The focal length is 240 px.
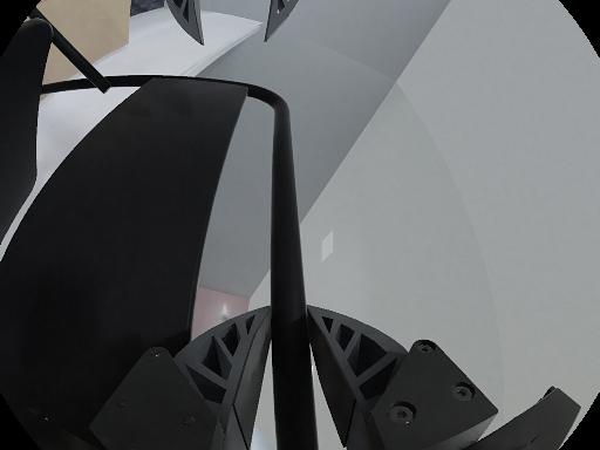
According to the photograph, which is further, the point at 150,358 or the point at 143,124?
the point at 143,124

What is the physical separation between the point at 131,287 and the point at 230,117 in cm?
16.2

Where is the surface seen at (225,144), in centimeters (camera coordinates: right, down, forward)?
(-5.4, -5.9, 16.1)

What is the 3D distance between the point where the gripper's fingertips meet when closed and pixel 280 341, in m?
0.024

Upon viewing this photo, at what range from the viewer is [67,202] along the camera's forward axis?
91 mm

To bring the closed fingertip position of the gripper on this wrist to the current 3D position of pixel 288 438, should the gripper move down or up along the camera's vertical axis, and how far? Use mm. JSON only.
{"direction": "down", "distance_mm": 30}

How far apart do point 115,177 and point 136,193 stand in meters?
0.024

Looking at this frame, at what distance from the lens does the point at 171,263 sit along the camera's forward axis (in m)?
0.095

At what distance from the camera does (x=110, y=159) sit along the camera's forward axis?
4.72 inches

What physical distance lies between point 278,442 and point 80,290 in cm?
10.5

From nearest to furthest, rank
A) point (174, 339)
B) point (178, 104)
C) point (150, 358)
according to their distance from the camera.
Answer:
point (150, 358)
point (174, 339)
point (178, 104)

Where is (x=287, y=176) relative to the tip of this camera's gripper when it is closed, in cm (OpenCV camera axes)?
(-0.3, -8.2, 4.0)

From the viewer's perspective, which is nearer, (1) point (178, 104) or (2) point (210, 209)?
(2) point (210, 209)

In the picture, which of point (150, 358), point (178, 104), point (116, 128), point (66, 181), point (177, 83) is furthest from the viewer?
point (177, 83)

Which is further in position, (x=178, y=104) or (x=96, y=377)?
(x=178, y=104)

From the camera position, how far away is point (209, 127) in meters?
0.170

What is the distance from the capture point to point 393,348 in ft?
0.203

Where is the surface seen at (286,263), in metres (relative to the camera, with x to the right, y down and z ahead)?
(-0.006, 0.018, 0.112)

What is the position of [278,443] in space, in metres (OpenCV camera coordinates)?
(-0.008, 0.084, 0.063)

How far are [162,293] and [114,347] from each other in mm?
33

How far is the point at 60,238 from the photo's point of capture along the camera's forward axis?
0.078 m

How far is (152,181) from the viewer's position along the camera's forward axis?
0.120 m

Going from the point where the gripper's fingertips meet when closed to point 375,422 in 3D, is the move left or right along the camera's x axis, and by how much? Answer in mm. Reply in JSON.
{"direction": "right", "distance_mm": 19}

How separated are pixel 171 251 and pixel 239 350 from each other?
0.199 feet

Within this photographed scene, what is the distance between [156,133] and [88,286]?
12.5 centimetres

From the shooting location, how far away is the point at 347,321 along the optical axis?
0.276 feet

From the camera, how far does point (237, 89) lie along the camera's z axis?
235 millimetres
